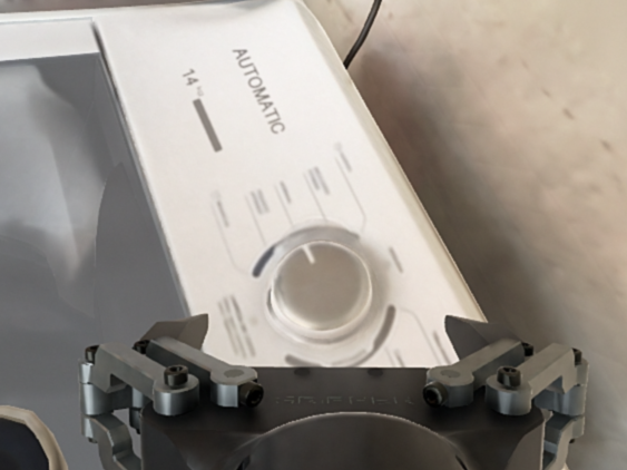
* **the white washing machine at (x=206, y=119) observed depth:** 14.4 inches
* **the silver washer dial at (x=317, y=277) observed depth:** 11.7 inches
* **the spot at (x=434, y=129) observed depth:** 20.4 inches
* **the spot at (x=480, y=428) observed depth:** 4.3 inches
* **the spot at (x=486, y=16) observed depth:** 17.3 inches
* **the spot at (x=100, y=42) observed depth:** 15.2 inches
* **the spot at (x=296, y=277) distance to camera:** 11.7 inches
